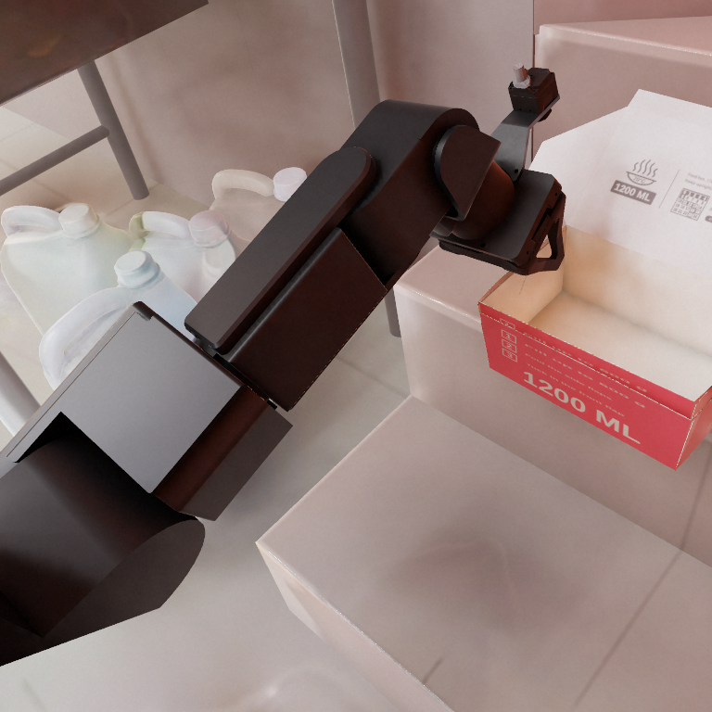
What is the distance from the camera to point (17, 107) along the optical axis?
198.5 centimetres

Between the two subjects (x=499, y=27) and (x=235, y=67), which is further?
(x=235, y=67)

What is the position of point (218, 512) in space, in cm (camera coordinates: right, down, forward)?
(-8.4, 9.5, 43.9)

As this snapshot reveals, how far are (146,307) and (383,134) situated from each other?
0.588ft

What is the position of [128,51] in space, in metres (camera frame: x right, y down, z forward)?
(-0.425, -0.569, 1.350)

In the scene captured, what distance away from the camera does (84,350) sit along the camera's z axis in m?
0.81

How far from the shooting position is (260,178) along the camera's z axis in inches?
39.34

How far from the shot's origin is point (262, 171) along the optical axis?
1.27 metres

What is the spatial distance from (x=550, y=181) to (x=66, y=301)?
747 millimetres

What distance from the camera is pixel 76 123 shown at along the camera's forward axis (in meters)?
1.75

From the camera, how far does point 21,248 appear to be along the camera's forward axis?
1011mm

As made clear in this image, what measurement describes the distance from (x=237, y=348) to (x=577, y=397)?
0.931 feet

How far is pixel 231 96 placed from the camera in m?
1.20

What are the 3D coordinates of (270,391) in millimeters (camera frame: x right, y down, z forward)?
(-51, 21, 429)

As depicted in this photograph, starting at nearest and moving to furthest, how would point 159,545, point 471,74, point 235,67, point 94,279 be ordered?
point 159,545 < point 471,74 < point 94,279 < point 235,67

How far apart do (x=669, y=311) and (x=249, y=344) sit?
36.4 centimetres

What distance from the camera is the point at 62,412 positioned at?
407 mm

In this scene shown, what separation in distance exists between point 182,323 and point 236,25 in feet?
1.62

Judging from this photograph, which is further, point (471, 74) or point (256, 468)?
point (471, 74)

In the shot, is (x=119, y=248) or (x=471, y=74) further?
(x=119, y=248)

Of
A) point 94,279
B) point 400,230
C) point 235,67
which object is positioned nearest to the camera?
point 400,230

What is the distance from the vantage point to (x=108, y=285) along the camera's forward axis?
3.242 feet

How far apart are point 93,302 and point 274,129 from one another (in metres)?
0.49
